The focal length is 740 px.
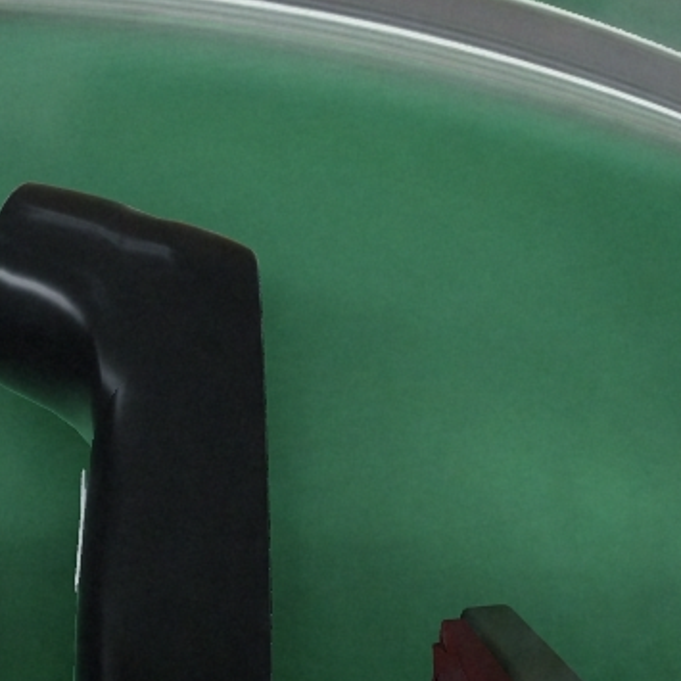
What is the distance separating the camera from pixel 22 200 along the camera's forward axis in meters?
0.101

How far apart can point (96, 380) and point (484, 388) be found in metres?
0.083

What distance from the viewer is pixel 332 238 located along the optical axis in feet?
0.526

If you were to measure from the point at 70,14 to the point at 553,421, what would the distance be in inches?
6.67

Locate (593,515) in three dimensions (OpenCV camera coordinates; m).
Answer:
(0.051, 0.033, 0.138)

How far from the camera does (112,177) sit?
15.7 centimetres

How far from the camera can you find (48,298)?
94mm

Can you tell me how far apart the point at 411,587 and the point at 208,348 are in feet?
0.193

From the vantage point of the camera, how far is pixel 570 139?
20.6cm

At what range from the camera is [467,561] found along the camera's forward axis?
0.126 metres

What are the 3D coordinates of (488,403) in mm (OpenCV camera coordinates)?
(30, 12, 146)

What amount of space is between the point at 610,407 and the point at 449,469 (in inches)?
1.72

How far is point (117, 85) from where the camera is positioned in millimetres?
175

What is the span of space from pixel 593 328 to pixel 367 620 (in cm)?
8.7

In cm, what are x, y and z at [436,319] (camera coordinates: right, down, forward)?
(2.0, -0.4, 15.5)

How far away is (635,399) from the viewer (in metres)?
0.157

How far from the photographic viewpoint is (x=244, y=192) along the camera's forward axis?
0.533 ft
